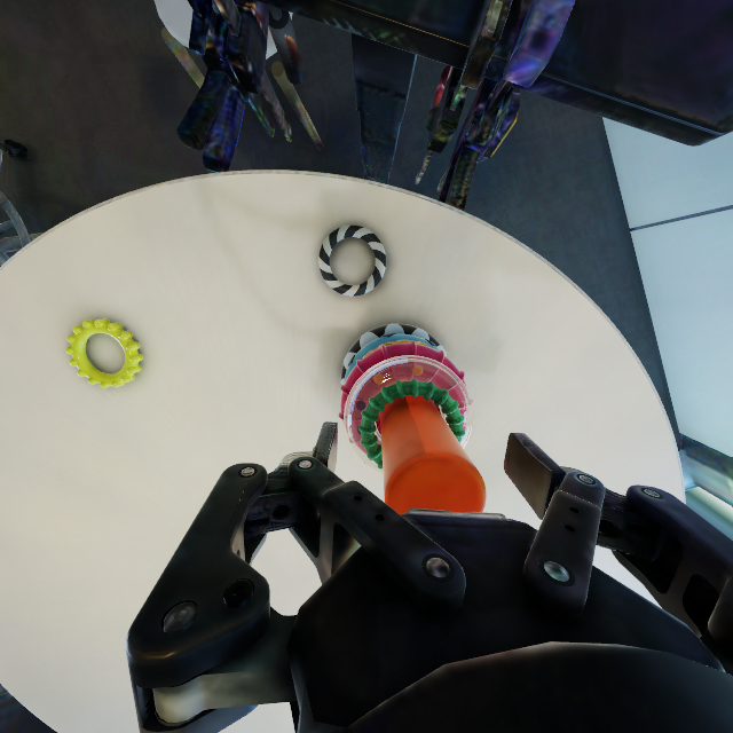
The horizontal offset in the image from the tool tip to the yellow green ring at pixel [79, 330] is 30 cm to the left.
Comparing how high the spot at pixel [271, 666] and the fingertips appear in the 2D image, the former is lower.
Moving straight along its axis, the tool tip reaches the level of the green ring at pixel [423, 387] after 1 cm.
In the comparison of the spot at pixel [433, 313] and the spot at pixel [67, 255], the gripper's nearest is the spot at pixel [433, 313].
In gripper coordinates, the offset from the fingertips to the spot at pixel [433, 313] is 3 cm to the right, 5 cm up and 14 cm forward.
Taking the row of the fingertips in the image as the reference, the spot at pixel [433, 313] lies above it.
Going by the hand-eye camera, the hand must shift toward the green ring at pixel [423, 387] up.
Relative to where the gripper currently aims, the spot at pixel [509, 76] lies 6 cm to the right and 21 cm up.
